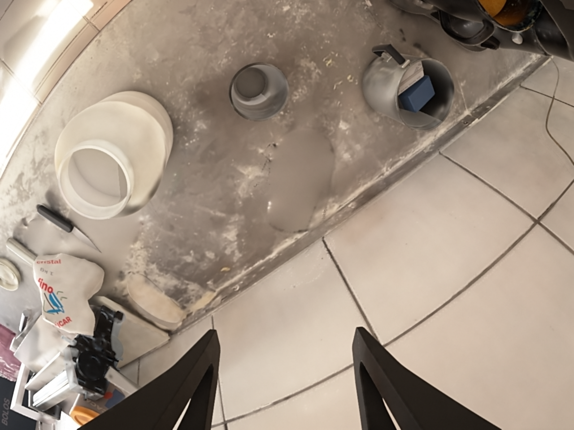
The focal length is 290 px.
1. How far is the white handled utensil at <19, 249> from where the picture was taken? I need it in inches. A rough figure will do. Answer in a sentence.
The distance between the lens and the white handled utensil at <19, 249> is 18 inches.
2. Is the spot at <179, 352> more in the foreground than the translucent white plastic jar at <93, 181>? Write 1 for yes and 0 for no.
0
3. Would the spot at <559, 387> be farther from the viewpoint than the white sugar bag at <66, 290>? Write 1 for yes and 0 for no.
0
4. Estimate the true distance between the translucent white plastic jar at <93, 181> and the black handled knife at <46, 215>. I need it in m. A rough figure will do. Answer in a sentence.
The translucent white plastic jar at <93, 181> and the black handled knife at <46, 215> are 0.21 meters apart.
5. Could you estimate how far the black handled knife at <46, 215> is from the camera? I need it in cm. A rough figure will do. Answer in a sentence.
The black handled knife at <46, 215> appears at a camera distance of 43 centimeters.
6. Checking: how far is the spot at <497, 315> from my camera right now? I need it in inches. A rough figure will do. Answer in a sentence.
The camera sees the spot at <497, 315> at a depth of 12 inches.
